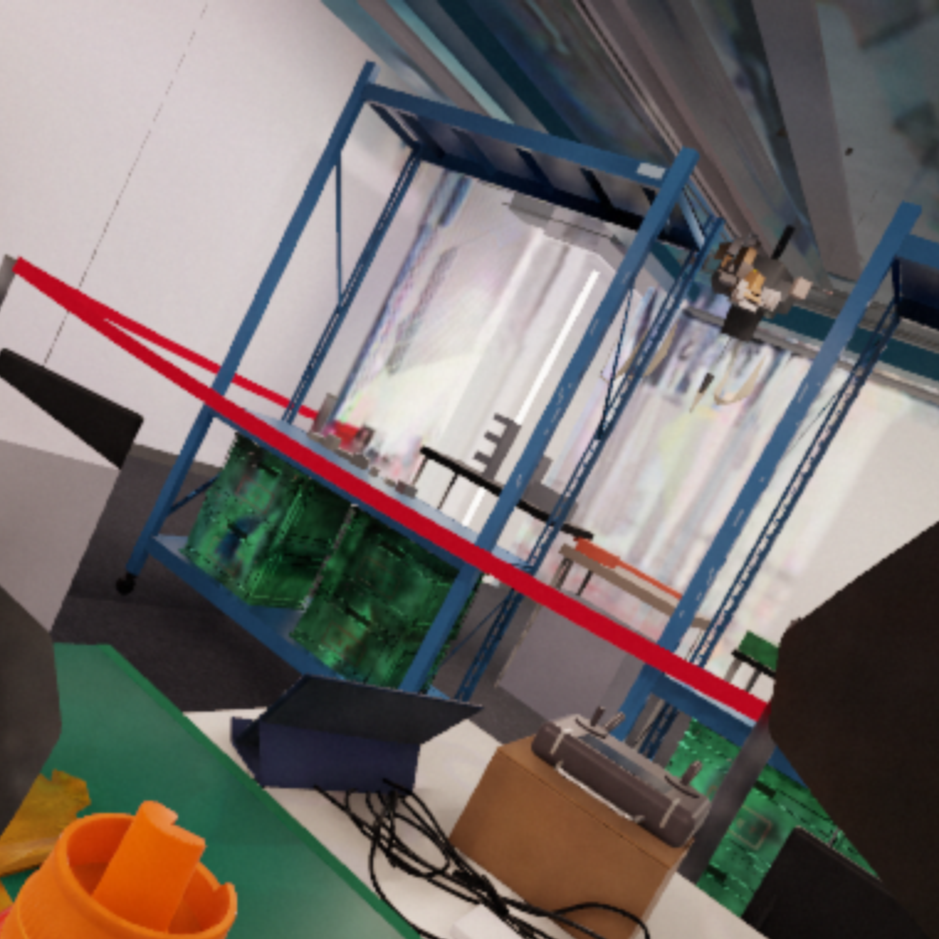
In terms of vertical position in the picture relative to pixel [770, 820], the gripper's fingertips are further up.
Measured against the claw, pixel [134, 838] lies left.
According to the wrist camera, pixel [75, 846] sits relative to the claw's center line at 11.7 centimetres down.
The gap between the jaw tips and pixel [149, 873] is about 16.9 centimetres.
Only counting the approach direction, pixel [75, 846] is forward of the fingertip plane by 12.7 centimetres.
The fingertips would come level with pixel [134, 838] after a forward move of 11.5 centimetres.
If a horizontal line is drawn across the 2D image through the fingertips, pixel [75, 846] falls below it.
